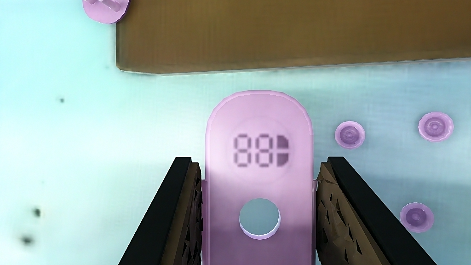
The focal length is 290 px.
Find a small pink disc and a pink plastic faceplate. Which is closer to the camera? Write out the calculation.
Small pink disc: pixel (348, 129), depth ~ 12.0 cm
Pink plastic faceplate: pixel (245, 130), depth ~ 7.3 cm
Comparison: 7.3 < 12.0
Closer to the camera: pink plastic faceplate
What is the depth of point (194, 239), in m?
0.066
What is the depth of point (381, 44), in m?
0.111
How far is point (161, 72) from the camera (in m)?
0.137
